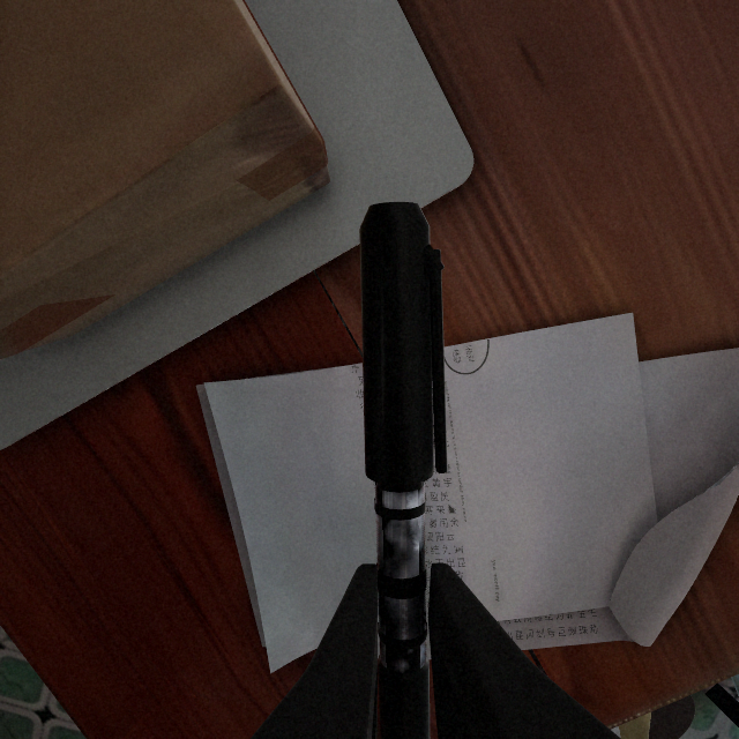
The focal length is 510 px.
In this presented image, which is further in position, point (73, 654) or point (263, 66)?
point (73, 654)

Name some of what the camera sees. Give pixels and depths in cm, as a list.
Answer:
- black pen [404,252]: 8.1 cm

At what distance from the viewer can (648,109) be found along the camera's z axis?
0.228 meters

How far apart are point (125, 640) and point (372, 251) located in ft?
0.956

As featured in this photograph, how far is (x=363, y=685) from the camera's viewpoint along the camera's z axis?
5.6cm

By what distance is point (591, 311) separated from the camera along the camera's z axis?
0.802 feet

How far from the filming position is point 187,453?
10.28 inches

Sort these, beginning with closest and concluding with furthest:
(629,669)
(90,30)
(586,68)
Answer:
(90,30) < (586,68) < (629,669)

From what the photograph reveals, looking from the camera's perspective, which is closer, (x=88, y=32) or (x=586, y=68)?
(x=88, y=32)

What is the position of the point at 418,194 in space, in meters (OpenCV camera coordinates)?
(0.021, -0.074, 0.219)

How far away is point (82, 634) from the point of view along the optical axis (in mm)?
281

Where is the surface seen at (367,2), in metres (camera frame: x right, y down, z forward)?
(-0.001, -0.147, 0.206)

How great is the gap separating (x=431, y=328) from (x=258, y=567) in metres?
0.213

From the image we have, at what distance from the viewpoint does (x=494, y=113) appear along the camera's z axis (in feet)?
0.755

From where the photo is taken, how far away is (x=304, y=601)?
26.7cm

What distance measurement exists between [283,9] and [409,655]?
231mm

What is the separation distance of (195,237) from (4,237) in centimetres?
7.3

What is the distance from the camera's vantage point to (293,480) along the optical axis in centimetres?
25.7
